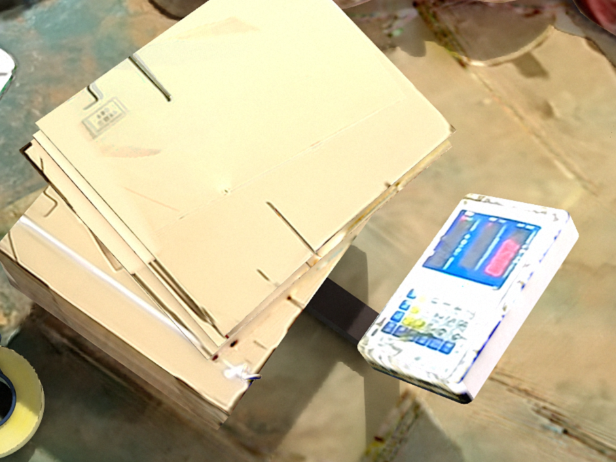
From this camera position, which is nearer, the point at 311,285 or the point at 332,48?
the point at 311,285

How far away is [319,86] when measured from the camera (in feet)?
3.79

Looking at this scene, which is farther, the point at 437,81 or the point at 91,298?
the point at 437,81

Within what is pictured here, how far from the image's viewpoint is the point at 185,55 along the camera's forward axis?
113.3cm

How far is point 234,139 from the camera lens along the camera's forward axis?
1.11 metres

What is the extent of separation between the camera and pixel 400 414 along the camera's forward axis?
1319mm

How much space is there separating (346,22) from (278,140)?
0.632 ft

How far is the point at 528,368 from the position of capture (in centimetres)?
137.6

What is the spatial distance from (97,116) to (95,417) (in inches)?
16.45

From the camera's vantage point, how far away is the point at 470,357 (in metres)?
0.93

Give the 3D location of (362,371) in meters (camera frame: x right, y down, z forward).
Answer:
(0.077, 0.200, 1.328)

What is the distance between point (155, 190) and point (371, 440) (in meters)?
0.49

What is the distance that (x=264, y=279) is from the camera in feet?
3.48

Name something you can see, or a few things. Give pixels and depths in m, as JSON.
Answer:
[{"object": "digital weighing scale", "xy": [428, 345], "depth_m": 0.963}, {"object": "flat box", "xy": [239, 127], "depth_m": 1.116}]

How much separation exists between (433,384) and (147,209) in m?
0.38

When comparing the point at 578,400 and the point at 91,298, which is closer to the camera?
the point at 91,298

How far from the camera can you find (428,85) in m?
1.50

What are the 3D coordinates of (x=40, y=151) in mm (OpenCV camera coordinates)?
(-313, -93, 1078)
